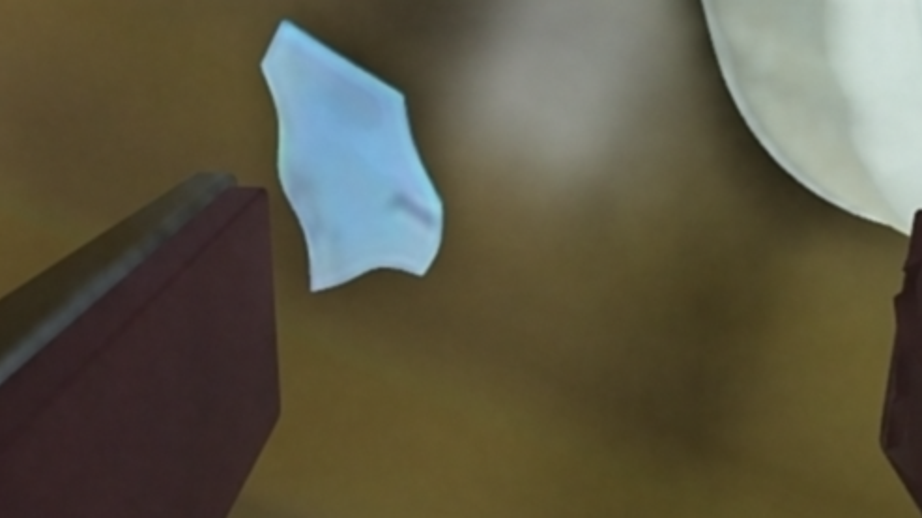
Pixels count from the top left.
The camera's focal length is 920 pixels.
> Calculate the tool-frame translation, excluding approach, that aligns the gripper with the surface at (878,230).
right 66 mm / down 31 mm
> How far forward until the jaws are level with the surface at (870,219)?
approximately 112 mm
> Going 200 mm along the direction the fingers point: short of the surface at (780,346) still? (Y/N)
N
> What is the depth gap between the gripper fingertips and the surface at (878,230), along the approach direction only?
approximately 112 mm
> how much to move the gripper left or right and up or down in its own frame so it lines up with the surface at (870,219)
right 64 mm / down 28 mm
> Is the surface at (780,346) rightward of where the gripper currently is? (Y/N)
Y
